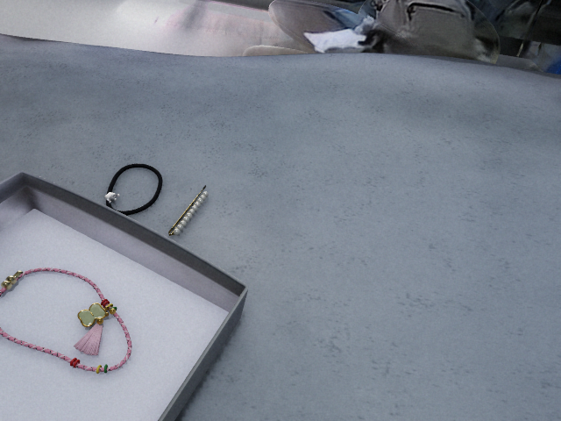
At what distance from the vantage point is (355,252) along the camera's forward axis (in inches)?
13.97

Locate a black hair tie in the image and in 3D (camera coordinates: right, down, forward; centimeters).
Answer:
[155, 196], at (-11.1, -1.2, 36.1)

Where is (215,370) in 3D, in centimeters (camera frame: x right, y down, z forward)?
(-4.3, 10.5, 26.5)

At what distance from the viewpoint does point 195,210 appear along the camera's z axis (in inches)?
14.09

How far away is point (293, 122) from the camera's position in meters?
0.46

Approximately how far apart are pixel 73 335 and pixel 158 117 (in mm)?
250

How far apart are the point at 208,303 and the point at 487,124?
419 mm

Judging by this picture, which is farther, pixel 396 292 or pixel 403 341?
pixel 396 292

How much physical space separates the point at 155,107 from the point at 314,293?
0.27m

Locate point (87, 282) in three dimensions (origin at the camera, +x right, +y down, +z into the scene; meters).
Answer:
(-0.138, 0.052, 0.289)

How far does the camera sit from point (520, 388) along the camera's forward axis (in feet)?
0.94

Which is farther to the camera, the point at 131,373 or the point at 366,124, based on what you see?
the point at 366,124

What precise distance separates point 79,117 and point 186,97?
4.51 inches

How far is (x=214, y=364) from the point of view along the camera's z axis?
10.53 inches

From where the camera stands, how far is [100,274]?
0.29 m

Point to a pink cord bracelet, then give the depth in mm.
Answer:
[91,337], 258 mm

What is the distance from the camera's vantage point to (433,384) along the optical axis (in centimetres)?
28.0

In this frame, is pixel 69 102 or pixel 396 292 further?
pixel 69 102

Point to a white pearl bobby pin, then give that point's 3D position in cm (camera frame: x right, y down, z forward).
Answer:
(196, 206), at (-7.4, -0.4, 35.9)

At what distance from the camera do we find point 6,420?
0.726 ft
